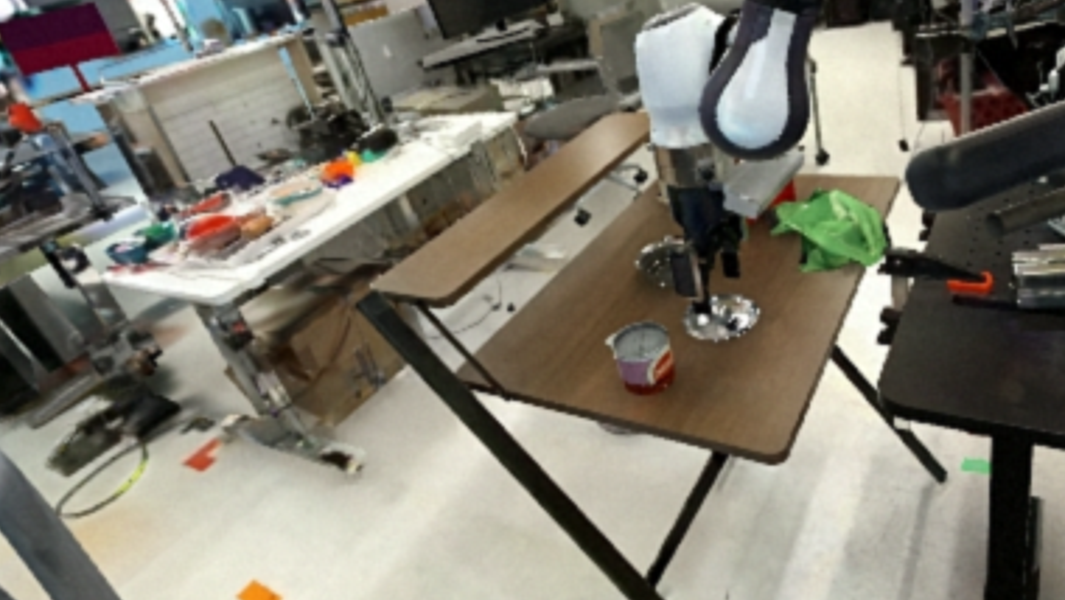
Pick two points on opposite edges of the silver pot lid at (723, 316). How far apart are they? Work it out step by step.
Physical size ≈ 9.3 cm
Edges: (684, 316), (756, 316)
Size in pixels = 756 − 684 = 72 px
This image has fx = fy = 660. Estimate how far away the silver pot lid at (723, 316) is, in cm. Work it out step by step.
Depth = focal length × physical size ÷ size in pixels = 660 × 9.3 ÷ 72 = 85.3 cm
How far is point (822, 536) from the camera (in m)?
1.332
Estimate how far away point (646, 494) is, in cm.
151.6
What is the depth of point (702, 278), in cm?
77.1
